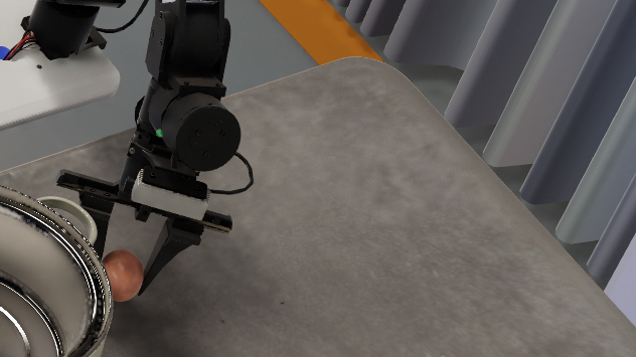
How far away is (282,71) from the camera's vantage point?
4.59 meters

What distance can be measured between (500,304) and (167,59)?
47.3 cm

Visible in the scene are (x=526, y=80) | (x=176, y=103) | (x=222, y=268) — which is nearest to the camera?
(x=176, y=103)

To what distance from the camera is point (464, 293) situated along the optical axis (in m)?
3.25

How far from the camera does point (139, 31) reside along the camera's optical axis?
14.954ft

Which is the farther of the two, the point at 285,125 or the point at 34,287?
the point at 285,125

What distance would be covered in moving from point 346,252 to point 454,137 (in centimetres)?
23.8

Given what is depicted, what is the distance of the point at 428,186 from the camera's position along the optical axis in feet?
10.98

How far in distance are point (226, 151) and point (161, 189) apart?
6.8 centimetres

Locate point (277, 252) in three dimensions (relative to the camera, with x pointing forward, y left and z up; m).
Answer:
(3.207, 0.039, -0.072)

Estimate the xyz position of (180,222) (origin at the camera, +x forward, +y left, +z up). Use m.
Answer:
(3.043, 0.126, -0.041)

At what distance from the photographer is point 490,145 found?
14.844 ft

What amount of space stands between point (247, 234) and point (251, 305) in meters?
0.09

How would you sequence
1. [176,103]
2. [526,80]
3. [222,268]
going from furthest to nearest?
1. [526,80]
2. [222,268]
3. [176,103]

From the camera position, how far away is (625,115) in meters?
4.32

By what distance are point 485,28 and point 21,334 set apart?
1.63 m

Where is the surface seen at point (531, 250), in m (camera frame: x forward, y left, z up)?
(3.327, -0.214, -0.072)

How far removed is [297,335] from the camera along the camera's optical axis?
313.5 centimetres

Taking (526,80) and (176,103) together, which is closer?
(176,103)

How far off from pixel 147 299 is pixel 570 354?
0.43m

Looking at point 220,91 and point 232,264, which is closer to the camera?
point 220,91

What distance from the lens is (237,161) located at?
3282 millimetres

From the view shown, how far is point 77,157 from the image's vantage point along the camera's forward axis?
321.3cm
